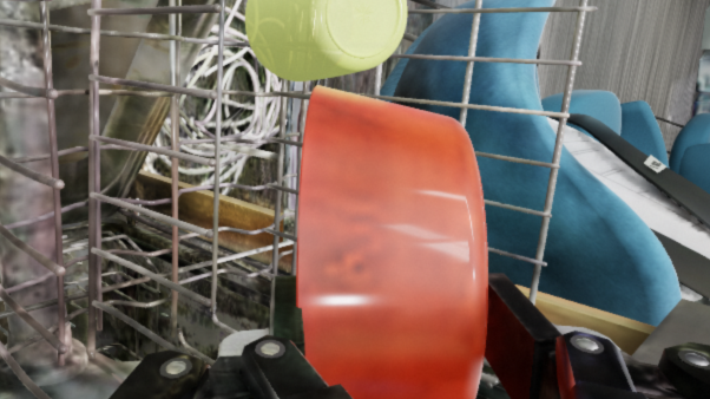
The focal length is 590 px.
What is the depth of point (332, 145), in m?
0.155
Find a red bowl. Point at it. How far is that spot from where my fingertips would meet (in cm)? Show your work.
Where the fingertips would meet: pixel (384, 302), depth: about 16.7 cm
Red bowl: pixel (376, 316), depth: about 14.4 cm
Forward = object depth - fingertip depth = 14.4 - 16.7 = -2.3 cm
Right of the fingertips: about -0.6 cm
Down from the fingertips: about -0.1 cm
Total distance = sqrt(forward^2 + right^2 + down^2) = sqrt((-2.3)^2 + (-0.6)^2 + (-0.1)^2) = 2.4 cm
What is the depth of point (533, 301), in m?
0.384
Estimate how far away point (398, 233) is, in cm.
14.6
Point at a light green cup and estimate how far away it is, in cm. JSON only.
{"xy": [310, 12], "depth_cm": 29.9}
